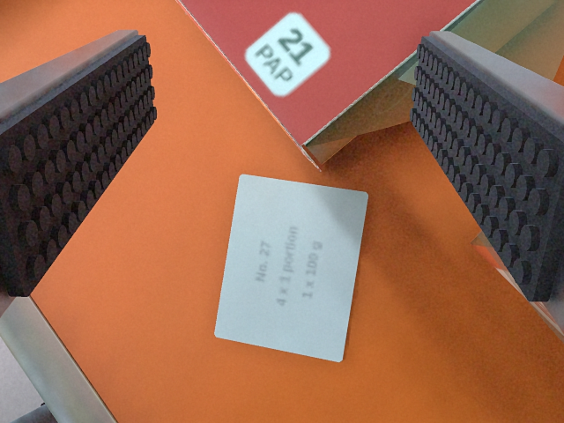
Side to side, the width of the small white card is about forty-eight millimetres.
The distance between the lens and the small white card is two hundred three millimetres.
